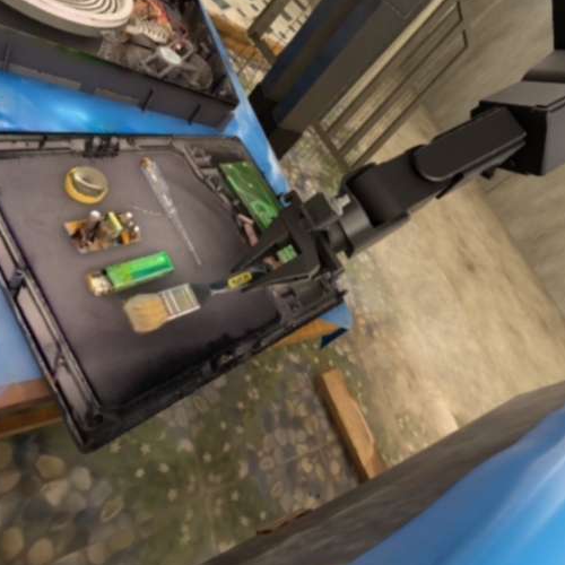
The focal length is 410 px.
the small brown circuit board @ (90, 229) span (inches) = 2.4
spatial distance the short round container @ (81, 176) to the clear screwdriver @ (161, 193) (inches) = 3.5
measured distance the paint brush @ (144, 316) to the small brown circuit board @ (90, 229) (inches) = 4.3
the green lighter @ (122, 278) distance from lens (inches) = 15.3
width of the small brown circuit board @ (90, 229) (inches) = 1.4
